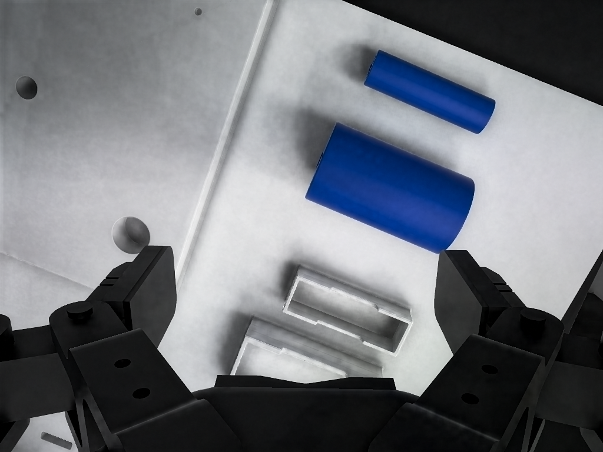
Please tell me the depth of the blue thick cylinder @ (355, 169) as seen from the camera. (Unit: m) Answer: 0.187
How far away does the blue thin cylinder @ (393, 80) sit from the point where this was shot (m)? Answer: 0.195
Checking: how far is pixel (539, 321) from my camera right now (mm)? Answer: 103
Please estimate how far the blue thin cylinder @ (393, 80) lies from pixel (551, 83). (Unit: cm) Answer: 6.9
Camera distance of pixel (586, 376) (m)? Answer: 0.100
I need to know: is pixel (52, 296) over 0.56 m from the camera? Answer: no
